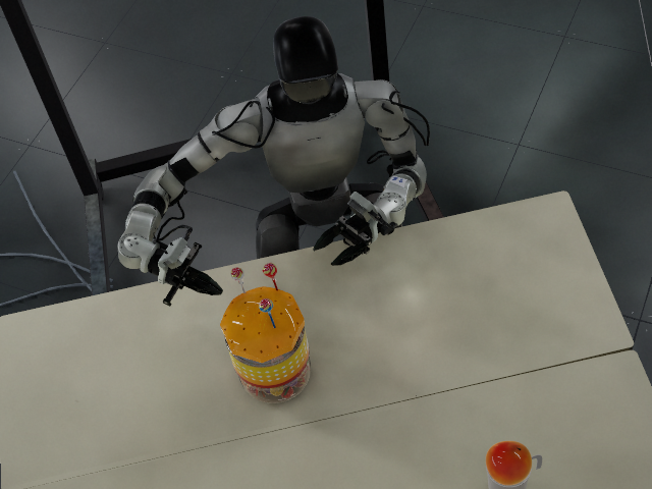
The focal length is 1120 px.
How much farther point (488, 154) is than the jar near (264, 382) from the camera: 1.4 meters.
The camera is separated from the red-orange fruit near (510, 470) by 1.9 meters.
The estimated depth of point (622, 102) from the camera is 3.6 meters.
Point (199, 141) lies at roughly 2.2 meters from the camera.
